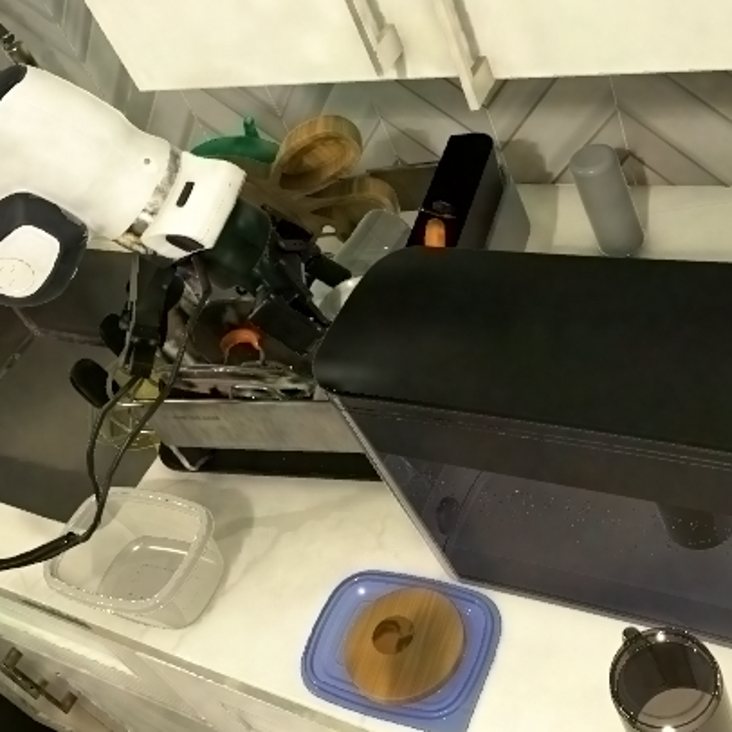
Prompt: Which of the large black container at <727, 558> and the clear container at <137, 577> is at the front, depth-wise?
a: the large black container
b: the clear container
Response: a

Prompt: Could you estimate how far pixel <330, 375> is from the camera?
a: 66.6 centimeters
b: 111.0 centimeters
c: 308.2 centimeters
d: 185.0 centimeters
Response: a

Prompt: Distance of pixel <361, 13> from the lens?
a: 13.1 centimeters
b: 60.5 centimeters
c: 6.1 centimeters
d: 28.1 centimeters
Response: b

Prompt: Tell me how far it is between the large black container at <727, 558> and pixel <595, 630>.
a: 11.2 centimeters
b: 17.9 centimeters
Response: b

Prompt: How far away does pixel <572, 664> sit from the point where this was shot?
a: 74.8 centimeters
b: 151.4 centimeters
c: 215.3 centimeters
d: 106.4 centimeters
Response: a

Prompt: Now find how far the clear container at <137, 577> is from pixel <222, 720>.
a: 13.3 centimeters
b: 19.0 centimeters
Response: b

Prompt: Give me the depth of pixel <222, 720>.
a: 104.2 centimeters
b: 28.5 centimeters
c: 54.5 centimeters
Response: a

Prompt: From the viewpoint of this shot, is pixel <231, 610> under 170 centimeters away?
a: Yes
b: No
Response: a

